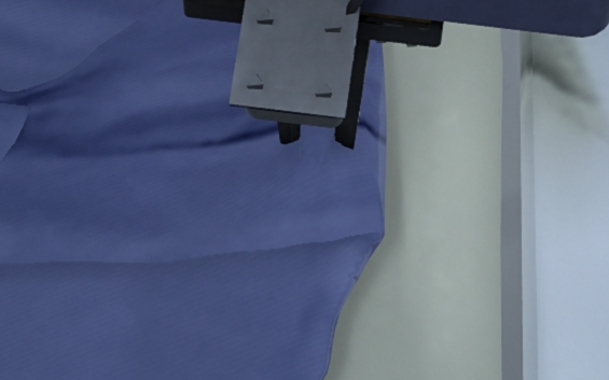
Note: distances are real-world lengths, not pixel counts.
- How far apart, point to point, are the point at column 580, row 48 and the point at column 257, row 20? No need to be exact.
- about 0.39m
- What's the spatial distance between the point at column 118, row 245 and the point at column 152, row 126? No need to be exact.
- about 0.05m
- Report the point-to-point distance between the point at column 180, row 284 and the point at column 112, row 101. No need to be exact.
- about 0.08m
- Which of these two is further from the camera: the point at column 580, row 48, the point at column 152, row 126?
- the point at column 580, row 48
